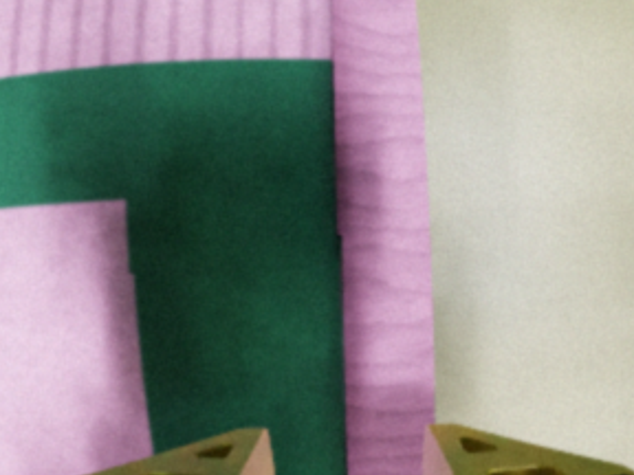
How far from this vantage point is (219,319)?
0.11 meters

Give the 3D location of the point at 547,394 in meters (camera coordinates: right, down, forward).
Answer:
(0.097, 0.066, 0.203)

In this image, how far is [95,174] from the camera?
0.10 metres

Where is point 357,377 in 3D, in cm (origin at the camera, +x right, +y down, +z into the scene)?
(0.9, 3.1, 11.6)

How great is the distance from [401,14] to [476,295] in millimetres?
118

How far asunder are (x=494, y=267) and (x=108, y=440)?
0.494ft

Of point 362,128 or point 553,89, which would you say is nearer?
point 362,128

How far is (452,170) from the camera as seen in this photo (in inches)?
7.56

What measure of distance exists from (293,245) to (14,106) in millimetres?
67

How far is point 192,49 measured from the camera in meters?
0.10

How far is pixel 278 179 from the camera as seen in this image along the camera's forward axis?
0.11m

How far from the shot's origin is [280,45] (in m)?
0.11

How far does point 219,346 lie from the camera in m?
0.11

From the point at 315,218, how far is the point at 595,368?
0.17 meters

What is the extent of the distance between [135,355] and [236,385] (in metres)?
0.02

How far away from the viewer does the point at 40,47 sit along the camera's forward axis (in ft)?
0.32

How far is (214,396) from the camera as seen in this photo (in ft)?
0.35

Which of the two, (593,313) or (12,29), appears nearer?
(12,29)

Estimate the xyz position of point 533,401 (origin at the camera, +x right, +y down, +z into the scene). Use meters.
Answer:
(0.091, 0.068, 0.202)

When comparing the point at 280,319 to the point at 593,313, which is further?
the point at 593,313

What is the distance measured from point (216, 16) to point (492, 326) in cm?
15.3
